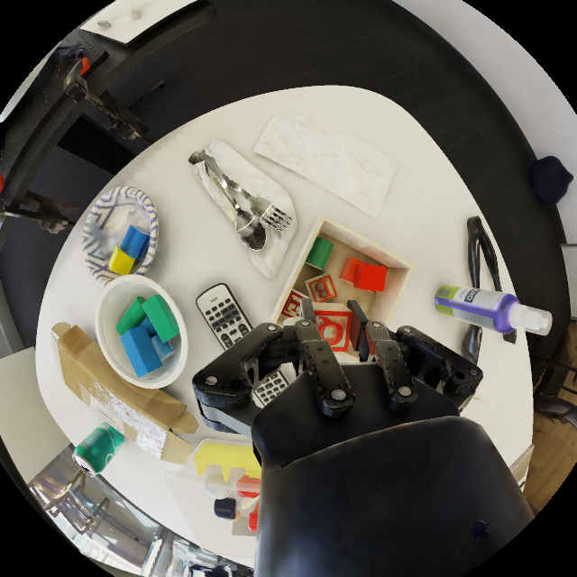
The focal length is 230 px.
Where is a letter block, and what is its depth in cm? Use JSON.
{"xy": [323, 282], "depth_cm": 27.7}
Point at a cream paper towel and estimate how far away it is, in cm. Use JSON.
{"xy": [373, 172], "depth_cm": 29.8}
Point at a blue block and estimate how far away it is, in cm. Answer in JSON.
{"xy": [145, 359], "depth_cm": 24.4}
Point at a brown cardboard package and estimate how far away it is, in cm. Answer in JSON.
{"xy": [152, 425], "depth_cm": 25.4}
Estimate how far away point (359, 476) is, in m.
0.03
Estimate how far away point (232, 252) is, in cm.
30.4
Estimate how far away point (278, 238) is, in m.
0.30
